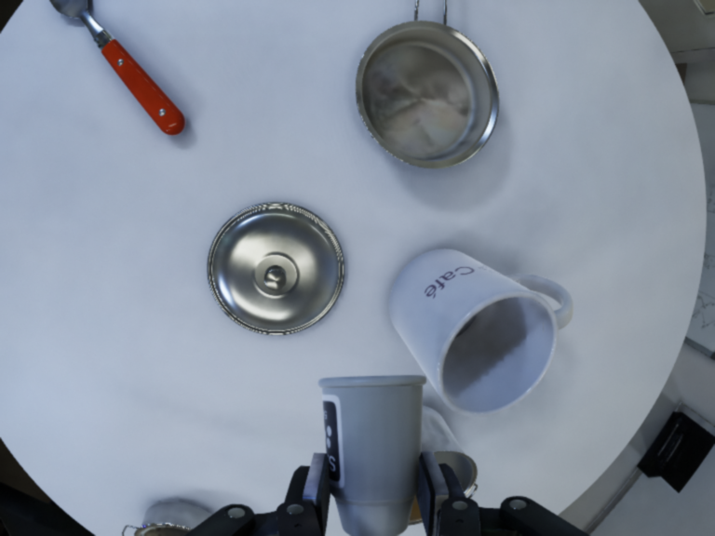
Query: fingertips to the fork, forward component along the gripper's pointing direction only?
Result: 4.4 cm
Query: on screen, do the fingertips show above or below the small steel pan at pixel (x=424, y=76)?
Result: below
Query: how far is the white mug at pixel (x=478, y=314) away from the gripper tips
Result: 17.5 cm
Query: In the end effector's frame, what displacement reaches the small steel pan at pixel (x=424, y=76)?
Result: 4.0 cm right, 22.1 cm up, 8.7 cm forward
